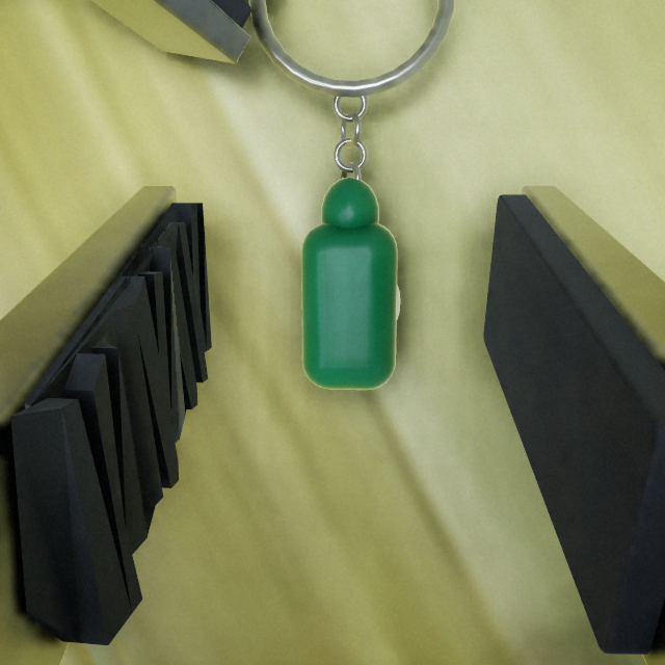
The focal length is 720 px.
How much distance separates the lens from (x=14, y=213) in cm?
10.8

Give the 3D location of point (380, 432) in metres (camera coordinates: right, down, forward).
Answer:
(0.007, 0.015, 0.107)

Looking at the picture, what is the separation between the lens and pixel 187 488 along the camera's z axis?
107mm

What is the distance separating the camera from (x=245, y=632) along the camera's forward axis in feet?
0.351

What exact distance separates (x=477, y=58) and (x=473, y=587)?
0.257ft

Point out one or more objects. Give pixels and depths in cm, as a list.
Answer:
- green keychain charm (336,331): 9.5 cm
- metal keyring (293,74): 9.4 cm

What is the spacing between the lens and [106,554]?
49 mm

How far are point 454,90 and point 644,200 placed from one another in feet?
0.107

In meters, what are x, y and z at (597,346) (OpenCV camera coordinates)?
(0.019, 0.001, 0.050)

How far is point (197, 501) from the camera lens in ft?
0.352

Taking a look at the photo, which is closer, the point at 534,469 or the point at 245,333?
the point at 534,469

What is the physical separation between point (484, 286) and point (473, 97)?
28 millimetres

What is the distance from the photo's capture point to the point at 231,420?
0.107m

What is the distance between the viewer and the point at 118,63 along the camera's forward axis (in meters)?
0.108

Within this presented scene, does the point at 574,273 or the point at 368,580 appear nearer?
the point at 574,273

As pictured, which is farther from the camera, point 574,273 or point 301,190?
point 301,190

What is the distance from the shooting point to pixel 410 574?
10.7 cm

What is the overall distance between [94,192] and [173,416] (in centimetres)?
5.0
